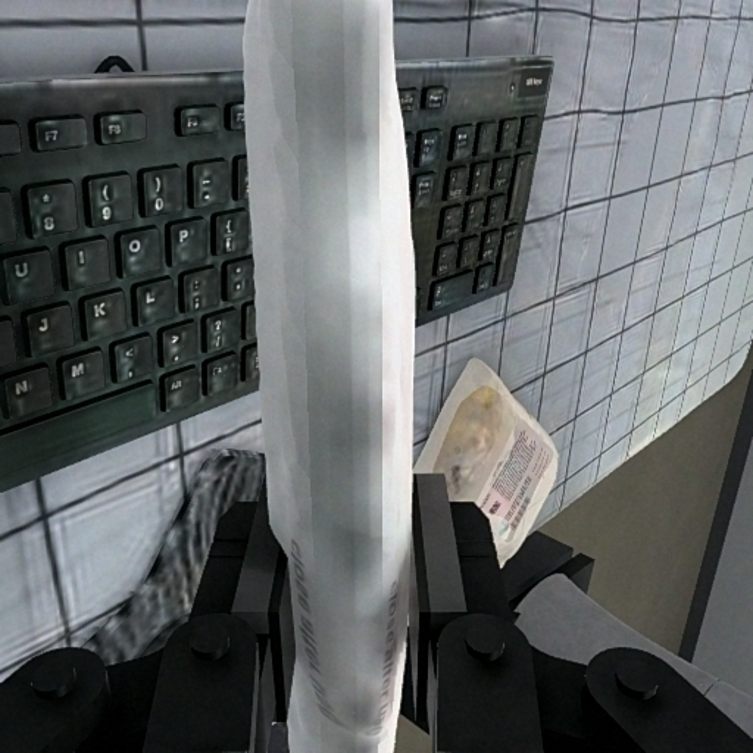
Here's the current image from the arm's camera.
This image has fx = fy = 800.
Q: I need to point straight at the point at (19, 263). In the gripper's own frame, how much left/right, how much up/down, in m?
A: The gripper should go 0.101 meters left and 0.013 meters up.
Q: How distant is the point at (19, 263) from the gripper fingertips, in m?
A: About 0.150 meters from the point at (19, 263).
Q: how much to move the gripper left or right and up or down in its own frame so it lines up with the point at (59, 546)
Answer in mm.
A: Shift 115 millimeters left and 103 millimeters down.
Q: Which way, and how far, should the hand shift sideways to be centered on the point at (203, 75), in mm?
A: I'd say 52 millimeters left.
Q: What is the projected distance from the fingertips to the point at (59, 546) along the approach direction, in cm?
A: 12.4 centimeters from the fingertips.
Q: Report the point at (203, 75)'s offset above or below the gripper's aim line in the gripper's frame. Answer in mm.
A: You'd move 59 millimeters up.
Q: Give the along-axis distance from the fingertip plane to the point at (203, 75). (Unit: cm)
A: 16.0 centimeters along the approach axis.
